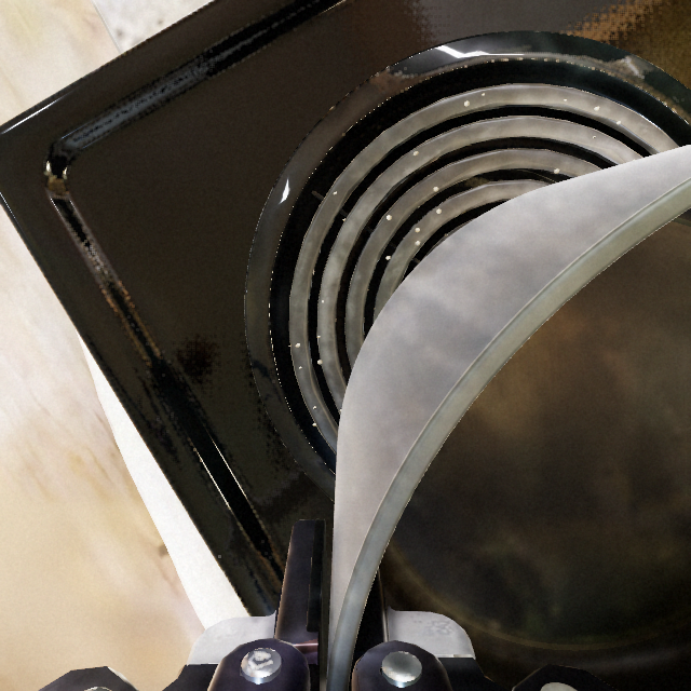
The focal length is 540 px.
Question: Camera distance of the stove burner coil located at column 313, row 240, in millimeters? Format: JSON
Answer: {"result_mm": 223}

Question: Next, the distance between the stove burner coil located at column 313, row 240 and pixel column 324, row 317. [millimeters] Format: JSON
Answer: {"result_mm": 33}

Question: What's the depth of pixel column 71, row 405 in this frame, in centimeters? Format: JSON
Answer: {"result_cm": 120.5}

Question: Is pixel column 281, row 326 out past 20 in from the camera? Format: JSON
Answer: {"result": false}

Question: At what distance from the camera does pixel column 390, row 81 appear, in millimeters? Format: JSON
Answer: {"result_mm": 220}

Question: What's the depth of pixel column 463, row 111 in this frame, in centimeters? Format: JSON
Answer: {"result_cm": 21.3}

